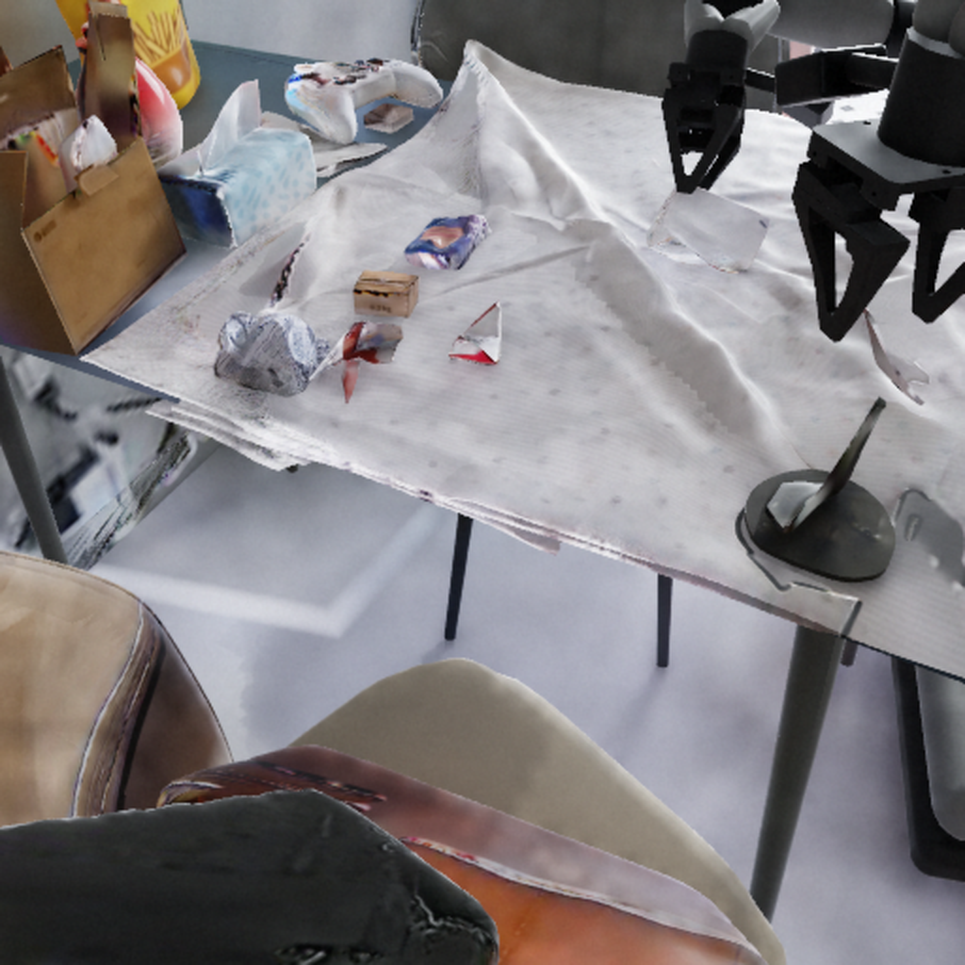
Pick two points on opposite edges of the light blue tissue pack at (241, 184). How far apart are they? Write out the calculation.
Real size ~ 9.9 cm
Edge pixels: (203, 140), (275, 222)
Size in pixels = sqrt((275 - 203)**2 + (222 - 140)**2) = 109 px
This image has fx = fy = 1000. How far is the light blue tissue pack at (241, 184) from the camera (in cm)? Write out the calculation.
Depth = focal length * real size / size in pixels = 1000 * 9.9 / 109 = 90.8 cm
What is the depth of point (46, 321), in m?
0.79
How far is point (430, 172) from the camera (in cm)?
100.6
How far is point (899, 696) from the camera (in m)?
1.29
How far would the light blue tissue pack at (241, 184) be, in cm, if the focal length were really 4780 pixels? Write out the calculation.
Depth = focal length * real size / size in pixels = 4780 * 9.9 / 109 = 434.1 cm
